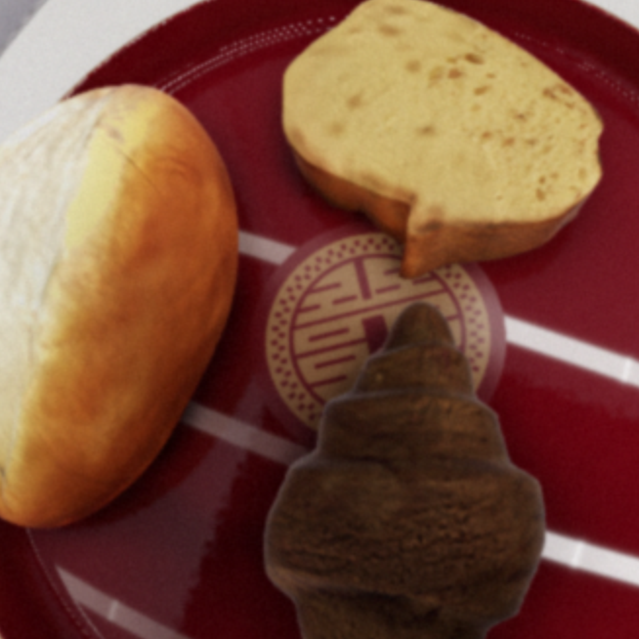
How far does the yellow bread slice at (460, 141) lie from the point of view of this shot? Approx. 17.6 cm
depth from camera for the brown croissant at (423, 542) Approx. 11.5 cm
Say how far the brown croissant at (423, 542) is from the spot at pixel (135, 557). Approx. 10.1 cm
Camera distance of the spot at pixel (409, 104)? Approx. 18.3 cm
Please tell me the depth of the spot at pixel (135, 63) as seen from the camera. Approx. 21.9 cm
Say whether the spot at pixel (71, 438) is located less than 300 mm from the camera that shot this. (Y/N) Y
